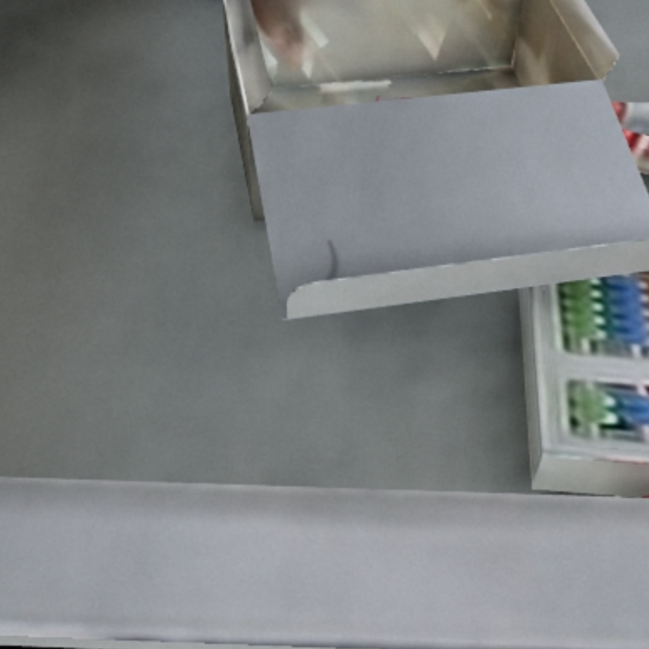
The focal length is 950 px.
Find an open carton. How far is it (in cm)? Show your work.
Location: (555, 183)
Edges: (241, 156), (611, 106)
Apparent size = sqrt((611 - 241)**2 + (156 - 106)**2) = 373 px
Actual size ~ 14.2 cm
Depth = focal length * actual size / apparent size = 950 * 14.2 / 373 = 36.2 cm
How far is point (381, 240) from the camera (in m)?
0.324
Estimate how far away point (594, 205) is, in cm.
33.9
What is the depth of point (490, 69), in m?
0.461
